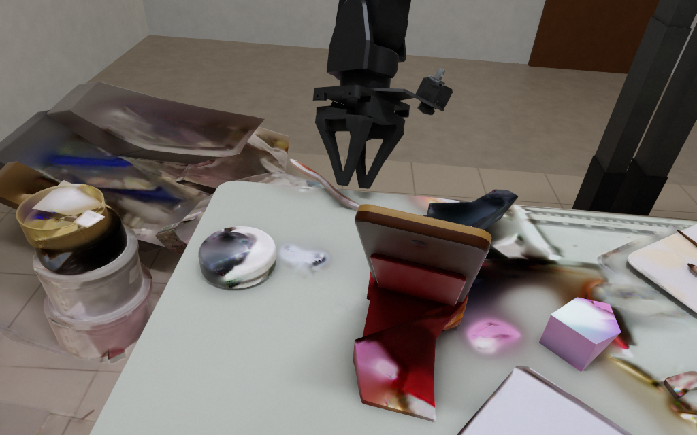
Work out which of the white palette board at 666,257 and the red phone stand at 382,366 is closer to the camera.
The red phone stand is nearer.
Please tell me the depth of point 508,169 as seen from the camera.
2.302 m or so.
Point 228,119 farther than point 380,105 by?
That's about 1.229 m.
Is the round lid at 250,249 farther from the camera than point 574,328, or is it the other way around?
the round lid at 250,249
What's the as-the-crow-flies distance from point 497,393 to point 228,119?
It comes to 1.578 m.
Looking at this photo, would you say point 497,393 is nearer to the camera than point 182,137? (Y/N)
Y.
